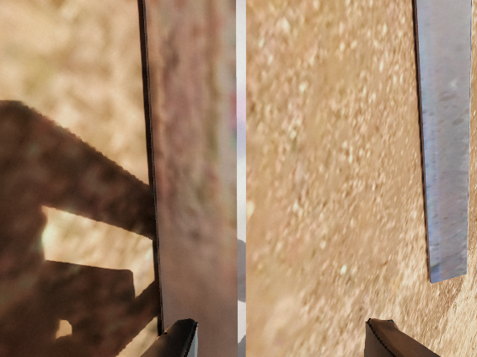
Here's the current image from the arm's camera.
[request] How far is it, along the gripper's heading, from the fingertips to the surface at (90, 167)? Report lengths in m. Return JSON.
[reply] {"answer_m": 0.006}
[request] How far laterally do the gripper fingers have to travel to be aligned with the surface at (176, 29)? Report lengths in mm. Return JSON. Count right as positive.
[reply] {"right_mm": -19}
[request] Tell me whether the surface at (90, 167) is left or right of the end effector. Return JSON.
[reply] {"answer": "left"}
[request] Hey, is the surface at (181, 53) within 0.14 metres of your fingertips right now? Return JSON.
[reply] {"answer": true}
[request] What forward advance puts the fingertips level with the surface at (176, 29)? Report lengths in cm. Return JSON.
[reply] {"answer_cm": 0.9}
